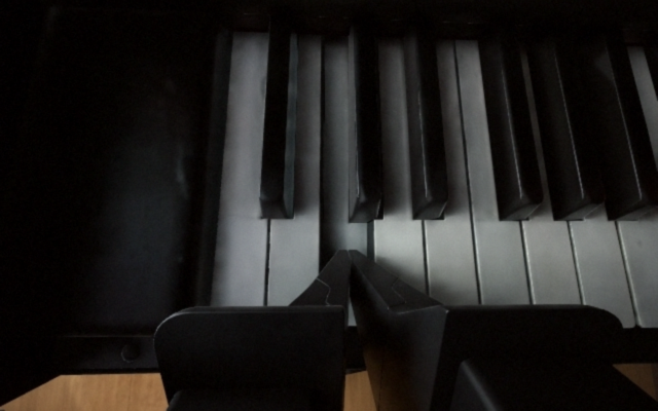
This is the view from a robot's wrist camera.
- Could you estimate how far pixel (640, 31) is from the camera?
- Roughly 12.3 cm.
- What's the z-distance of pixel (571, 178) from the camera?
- Roughly 10.7 cm.
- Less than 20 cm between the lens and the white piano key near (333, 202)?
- Yes.
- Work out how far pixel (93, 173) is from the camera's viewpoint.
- Roughly 9.6 cm.
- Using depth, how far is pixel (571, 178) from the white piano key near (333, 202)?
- Roughly 10.8 cm.
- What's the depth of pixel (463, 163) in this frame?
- Roughly 11.6 cm.
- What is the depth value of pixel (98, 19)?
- Roughly 10.7 cm.
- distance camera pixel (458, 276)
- Roughly 10.6 cm.
